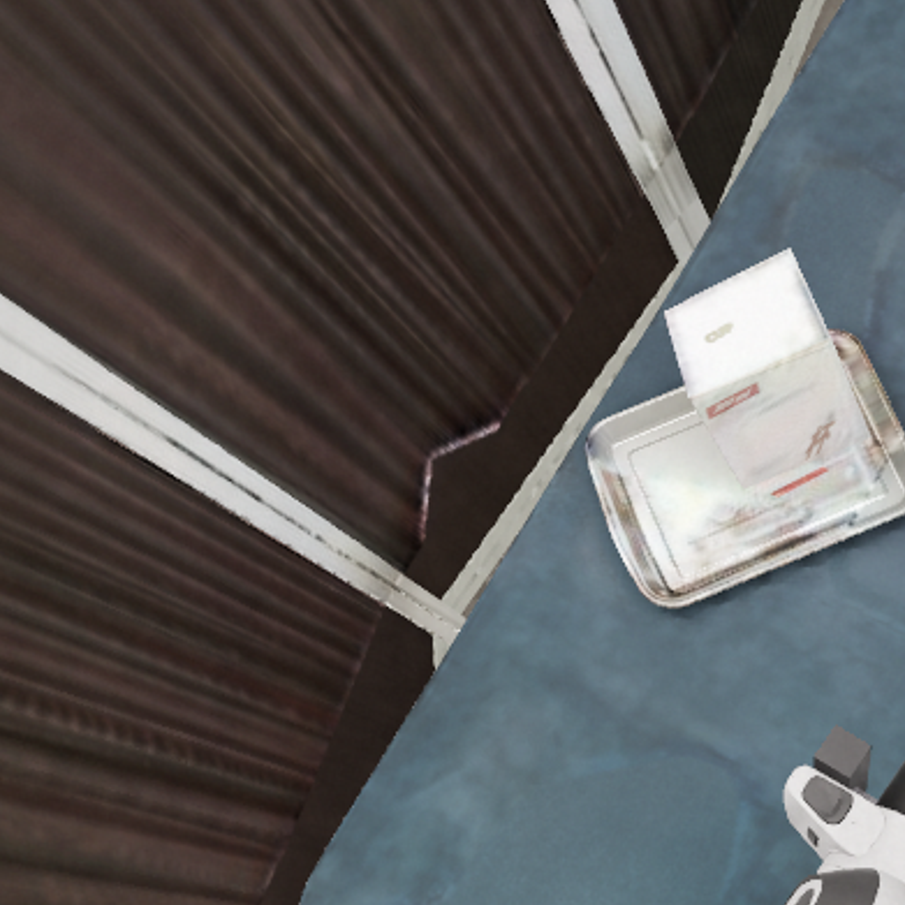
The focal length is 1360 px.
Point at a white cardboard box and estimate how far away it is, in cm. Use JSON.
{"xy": [802, 410], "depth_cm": 108.1}
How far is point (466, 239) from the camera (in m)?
1.603
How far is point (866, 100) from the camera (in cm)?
124.6
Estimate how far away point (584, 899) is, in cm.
113.9
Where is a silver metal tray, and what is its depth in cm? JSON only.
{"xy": [649, 510], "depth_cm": 121.1}
